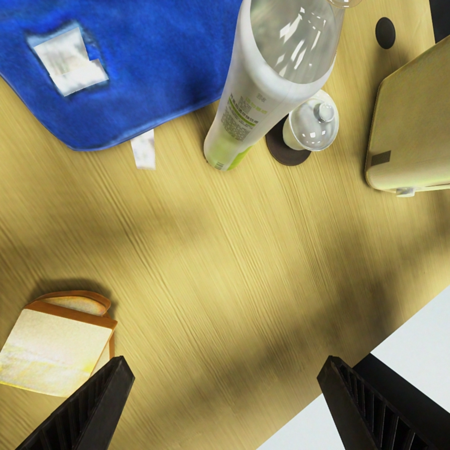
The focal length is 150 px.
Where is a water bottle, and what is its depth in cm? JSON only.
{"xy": [270, 34], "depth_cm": 7.3}
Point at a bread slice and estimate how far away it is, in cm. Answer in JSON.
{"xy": [79, 300], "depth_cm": 19.1}
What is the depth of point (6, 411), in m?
0.21
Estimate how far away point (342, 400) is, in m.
0.07
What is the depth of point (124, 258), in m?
0.23
